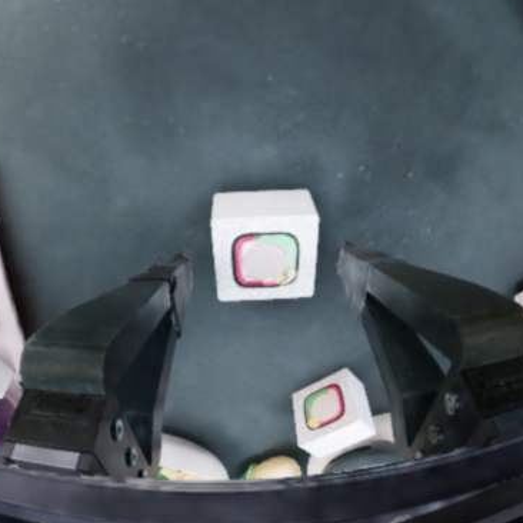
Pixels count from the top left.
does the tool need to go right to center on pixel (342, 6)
yes
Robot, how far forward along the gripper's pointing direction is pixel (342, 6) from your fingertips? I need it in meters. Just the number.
0.018
